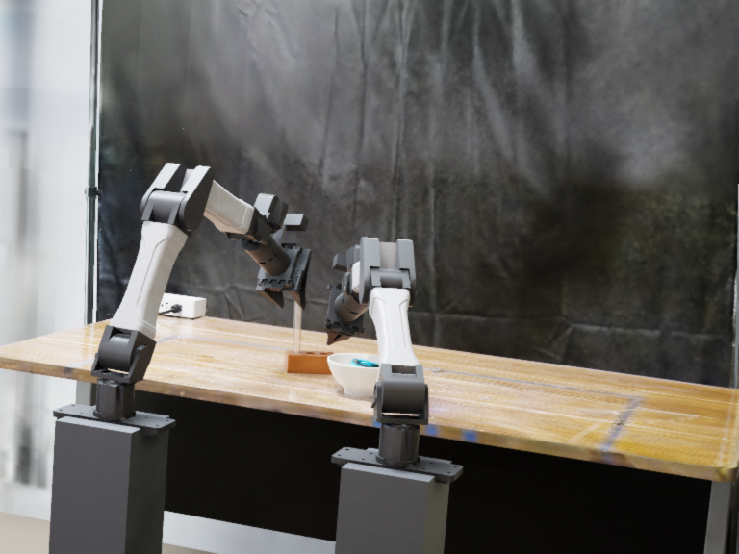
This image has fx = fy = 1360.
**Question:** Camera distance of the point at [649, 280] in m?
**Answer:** 3.06 m or so.

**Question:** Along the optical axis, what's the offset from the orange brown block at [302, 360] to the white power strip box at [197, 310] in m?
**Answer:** 0.55 m, approximately.

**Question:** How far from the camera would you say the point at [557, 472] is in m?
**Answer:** The point at [557, 472] sits about 3.13 m away.

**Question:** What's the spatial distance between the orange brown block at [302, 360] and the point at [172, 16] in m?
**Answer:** Close to 1.02 m.

